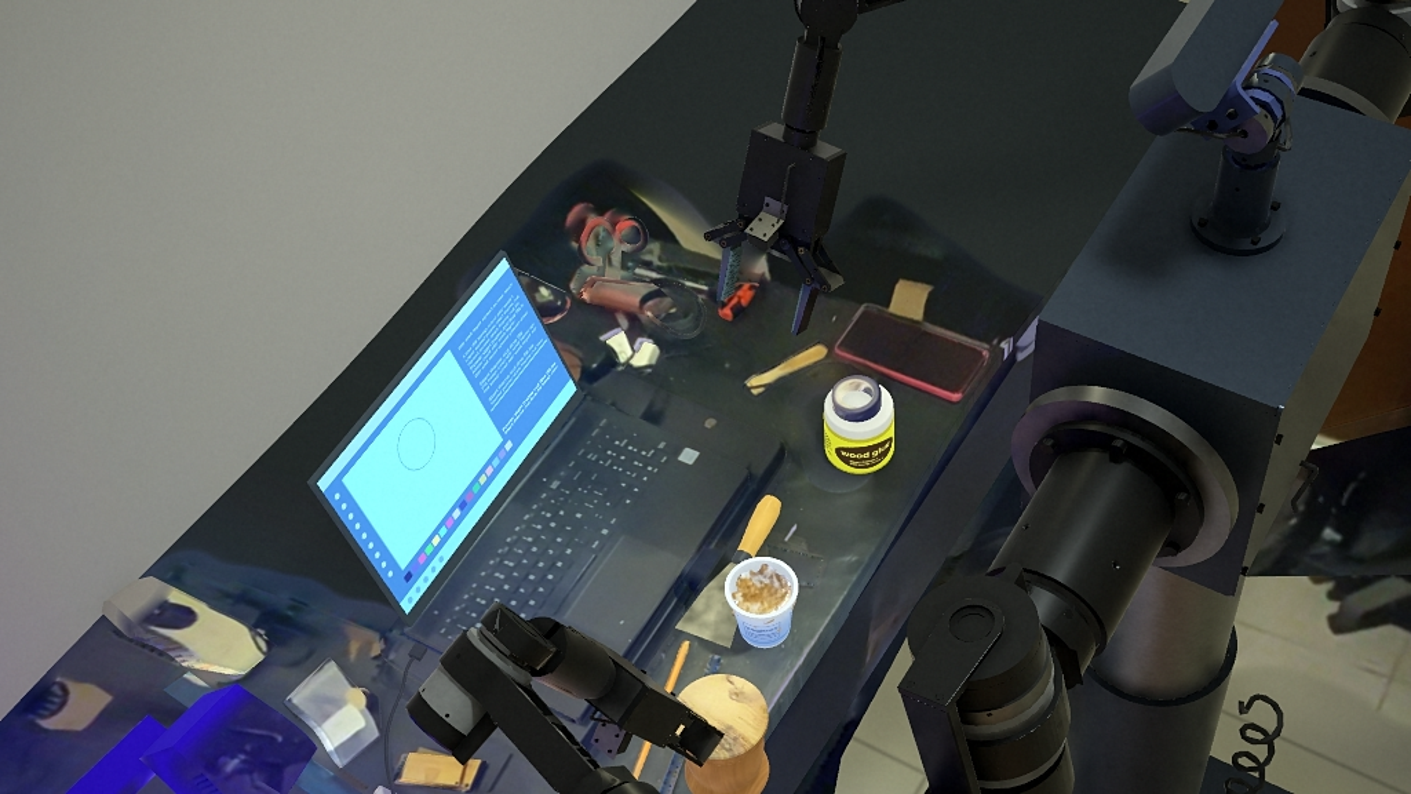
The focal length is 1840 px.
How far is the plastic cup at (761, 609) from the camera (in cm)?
192.1
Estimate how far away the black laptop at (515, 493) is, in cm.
190.8
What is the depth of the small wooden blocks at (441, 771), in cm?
188.8
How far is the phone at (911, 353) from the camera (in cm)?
225.0
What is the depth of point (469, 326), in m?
1.955
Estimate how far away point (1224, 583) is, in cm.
139.0
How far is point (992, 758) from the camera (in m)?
1.168
